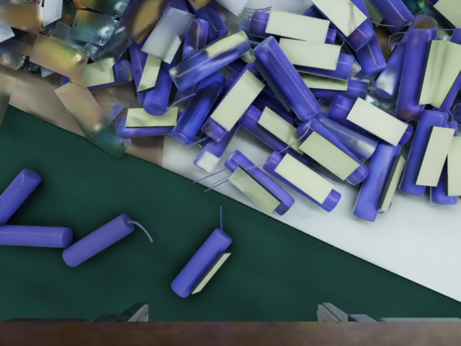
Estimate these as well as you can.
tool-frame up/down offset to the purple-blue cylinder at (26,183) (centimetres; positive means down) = -8.3
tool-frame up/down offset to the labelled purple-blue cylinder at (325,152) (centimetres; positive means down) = -10.1
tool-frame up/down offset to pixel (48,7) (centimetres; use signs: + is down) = -21.8
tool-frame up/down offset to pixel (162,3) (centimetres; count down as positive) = -21.8
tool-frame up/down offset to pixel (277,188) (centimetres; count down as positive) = -7.5
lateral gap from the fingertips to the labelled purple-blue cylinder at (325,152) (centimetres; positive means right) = 7.2
